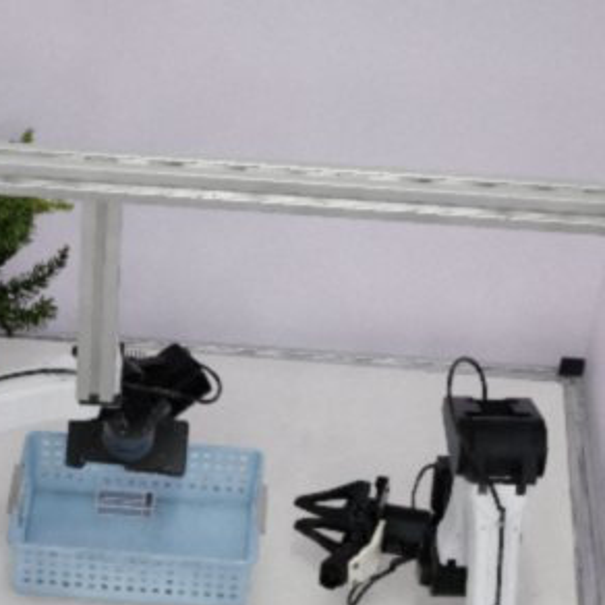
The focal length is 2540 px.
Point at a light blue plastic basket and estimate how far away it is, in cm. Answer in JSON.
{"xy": [71, 531], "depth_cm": 303.2}
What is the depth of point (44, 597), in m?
2.946
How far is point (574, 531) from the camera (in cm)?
311.8
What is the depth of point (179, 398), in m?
2.805
